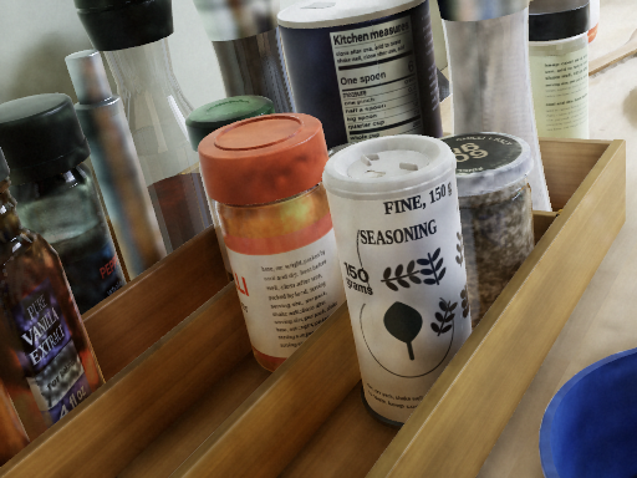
| closer to camera (the point at (572, 299) vs the white shaker located at (414, 220)) | white shaker located at (414, 220) |
| distance from camera to the slim grey cylinder located at (120, 148) (inches) | 15.4 |
| nearest to cam (the point at (557, 60)|the point at (156, 299)) | point at (156, 299) |
| distance camera to the point at (465, 305) (inches) | 11.9 |
| viewer distance to the point at (362, 387) (inches) | 13.3 |
| farther object (the point at (34, 410) | the point at (110, 0)) | point at (110, 0) |
